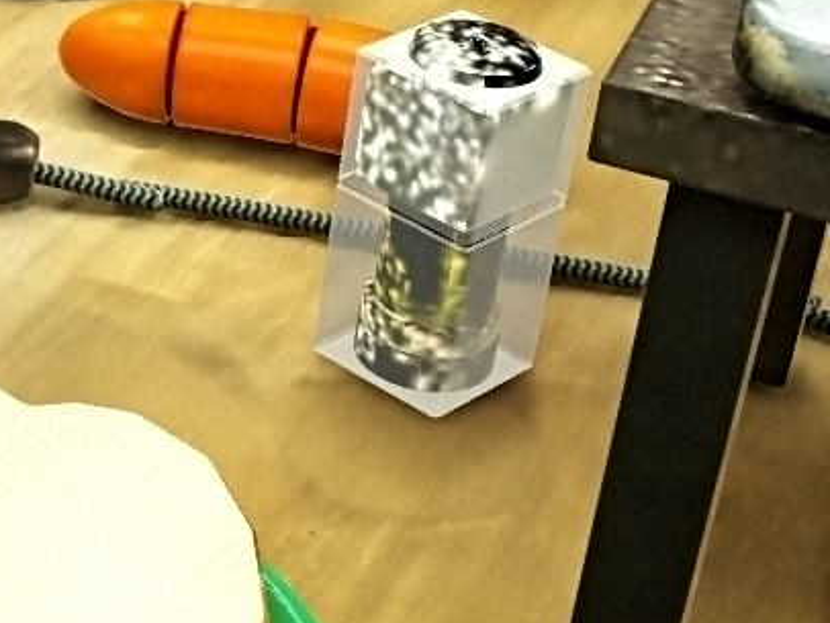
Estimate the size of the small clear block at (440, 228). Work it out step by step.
True size ≈ 8.8 cm
Edges: (406, 402), (483, 18)
Apparent size = √((483 − 406)² + (402 − 18)²) = 392 px
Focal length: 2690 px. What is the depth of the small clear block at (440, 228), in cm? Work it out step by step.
Distance = focal length × true size ÷ apparent size = 2690 × 8.8 ÷ 392 = 60.4 cm
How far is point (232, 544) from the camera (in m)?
0.468
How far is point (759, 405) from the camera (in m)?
0.626
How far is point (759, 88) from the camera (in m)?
0.418
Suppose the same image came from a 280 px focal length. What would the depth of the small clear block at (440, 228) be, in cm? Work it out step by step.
Distance = focal length × true size ÷ apparent size = 280 × 8.8 ÷ 392 = 6.3 cm
